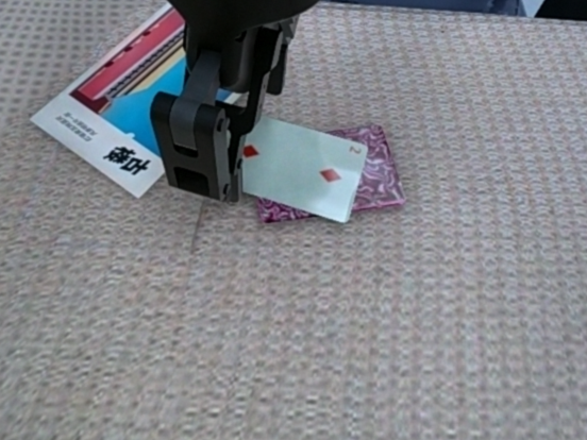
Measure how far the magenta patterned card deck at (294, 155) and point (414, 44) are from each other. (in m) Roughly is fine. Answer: Roughly 0.14 metres.
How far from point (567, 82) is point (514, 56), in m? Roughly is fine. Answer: Roughly 0.04 metres.
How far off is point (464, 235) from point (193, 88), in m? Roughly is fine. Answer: Roughly 0.19 metres.
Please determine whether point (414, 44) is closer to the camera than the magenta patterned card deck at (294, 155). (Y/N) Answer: N.
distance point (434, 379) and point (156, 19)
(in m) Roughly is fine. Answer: Roughly 0.30 metres.
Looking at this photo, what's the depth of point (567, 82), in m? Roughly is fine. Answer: Roughly 0.36 metres.
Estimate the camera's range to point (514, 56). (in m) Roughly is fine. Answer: Roughly 0.37 metres.
